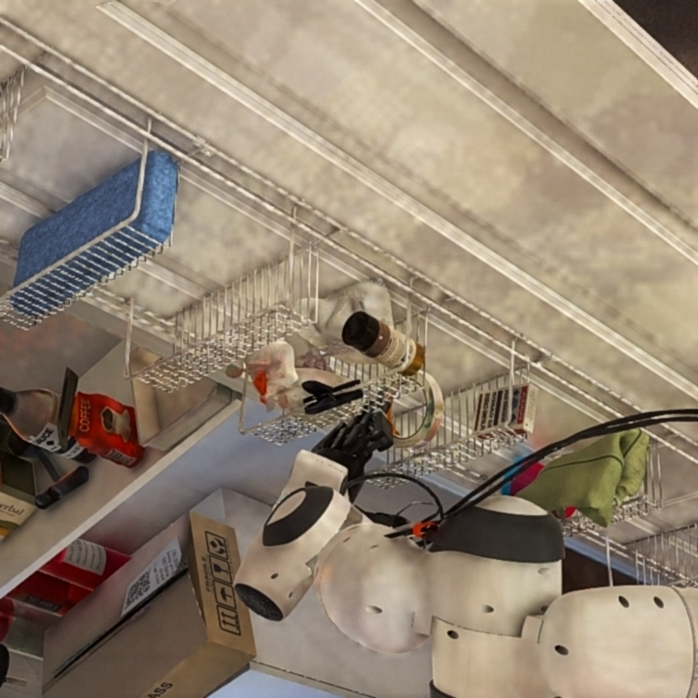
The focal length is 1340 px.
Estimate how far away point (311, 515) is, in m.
1.500
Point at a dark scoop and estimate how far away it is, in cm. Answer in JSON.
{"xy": [42, 502], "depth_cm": 220.2}
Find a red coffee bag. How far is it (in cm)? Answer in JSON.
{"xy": [95, 421], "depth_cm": 202.5}
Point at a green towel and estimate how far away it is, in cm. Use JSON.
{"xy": [563, 477], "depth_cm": 185.7}
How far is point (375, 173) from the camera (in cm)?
143.6
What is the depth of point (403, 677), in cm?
270.2
